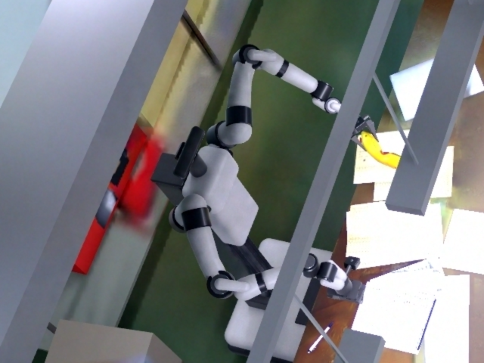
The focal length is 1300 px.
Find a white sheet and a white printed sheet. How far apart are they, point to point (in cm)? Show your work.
White sheet: pixel (442, 345), depth ≈ 414.3 cm
White printed sheet: pixel (414, 277), depth ≈ 429.0 cm
Gap in the image plane ≈ 21.5 cm
Depth gap = 429.0 − 414.3 = 14.7 cm
Straight-line distance = √(gap in the image plane² + depth gap²) = √(21.5² + 14.7²) = 26.0 cm
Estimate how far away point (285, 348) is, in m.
5.053
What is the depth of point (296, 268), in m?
3.048
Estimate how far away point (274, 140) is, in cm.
578.5
